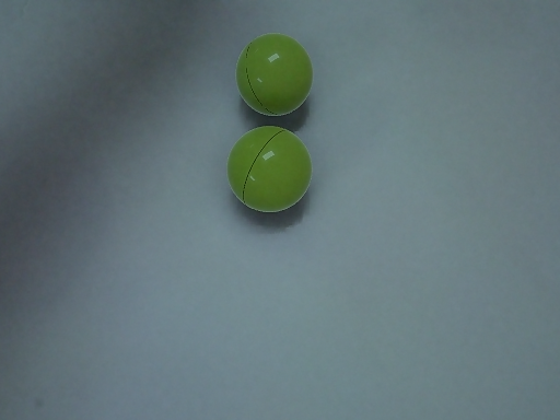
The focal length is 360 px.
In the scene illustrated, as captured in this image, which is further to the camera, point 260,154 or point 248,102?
point 248,102

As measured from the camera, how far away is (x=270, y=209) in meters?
0.141

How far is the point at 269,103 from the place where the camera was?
0.503ft

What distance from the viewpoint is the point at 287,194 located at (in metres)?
0.135

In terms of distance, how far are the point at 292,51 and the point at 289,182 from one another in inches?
2.20

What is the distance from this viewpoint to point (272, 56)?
0.145 m

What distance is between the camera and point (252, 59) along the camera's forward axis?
0.483 ft

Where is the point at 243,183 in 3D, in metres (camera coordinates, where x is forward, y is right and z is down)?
(0.134, -0.014, -0.010)

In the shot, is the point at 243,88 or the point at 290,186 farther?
the point at 243,88

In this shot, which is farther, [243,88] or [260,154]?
[243,88]

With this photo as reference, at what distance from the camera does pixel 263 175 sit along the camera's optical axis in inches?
5.14

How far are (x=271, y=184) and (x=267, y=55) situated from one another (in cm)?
5.5

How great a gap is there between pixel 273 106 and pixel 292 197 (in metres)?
0.044

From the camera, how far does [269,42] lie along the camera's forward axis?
0.147m

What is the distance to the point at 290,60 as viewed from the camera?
0.146 m

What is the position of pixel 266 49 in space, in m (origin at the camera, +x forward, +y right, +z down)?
(0.146, -0.006, -0.065)

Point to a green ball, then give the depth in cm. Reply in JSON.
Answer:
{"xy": [272, 152], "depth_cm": 13.1}
